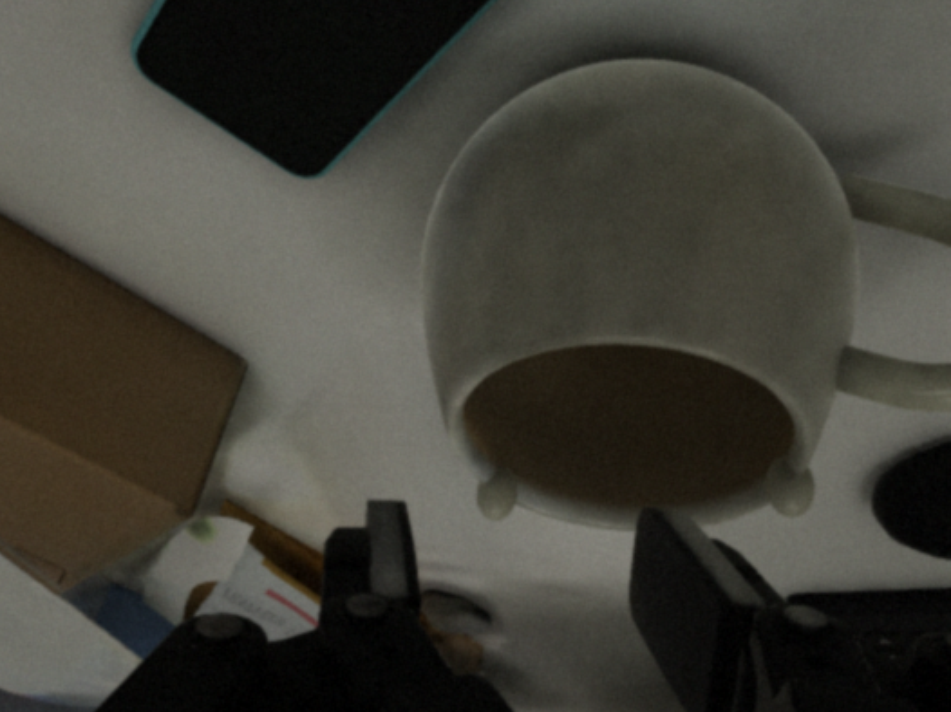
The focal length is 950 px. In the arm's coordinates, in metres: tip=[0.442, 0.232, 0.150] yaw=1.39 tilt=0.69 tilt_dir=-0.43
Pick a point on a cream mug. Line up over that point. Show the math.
Cream mug: at (568, 376)
Going straight down, the gripper lands at: (558, 221)
Offset right in the picture ≈ 0.021 m
Offset up in the picture ≈ -0.096 m
Picture right, in the arm's axes = (cos(yaw), sin(yaw)) = (cos(1.39), sin(1.39)) = (0.180, 0.984)
Picture up, in the arm's axes = (-sin(yaw), cos(yaw)) = (-0.984, 0.180)
Move = offset right × picture right + offset up × picture up = 0.021 × (0.180, 0.984) + (-0.096) × (-0.984, 0.180) = (0.098, 0.003) m
Target = tip + move = (0.442, 0.232) + (0.098, 0.003) = (0.540, 0.235) m
Length of the move = √(0.098² + 0.003²) = 0.098 m
Lined up to begin with (within 0.02 m)? 0.098 ≥ 0.02, so no
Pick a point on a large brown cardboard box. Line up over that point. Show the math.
Large brown cardboard box: at (118, 402)
Going straight down, the gripper lands at: (558, 221)
Offset right in the picture ≈ -0.142 m
Offset up in the picture ≈ -0.157 m
Picture right, in the arm's axes = (cos(yaw), sin(yaw)) = (cos(1.39), sin(1.39)) = (0.180, 0.984)
Picture up, in the arm's axes = (-sin(yaw), cos(yaw)) = (-0.984, 0.180)
Move = offset right × picture right + offset up × picture up = -0.142 × (0.180, 0.984) + (-0.157) × (-0.984, 0.180) = (0.129, -0.168) m
Target = tip + move = (0.442, 0.232) + (0.129, -0.168) = (0.571, 0.064) m
Length of the move = √(0.129² + (-0.168)²) = 0.212 m
Lined up to begin with (within 0.02 m)? 0.212 ≥ 0.02, so no
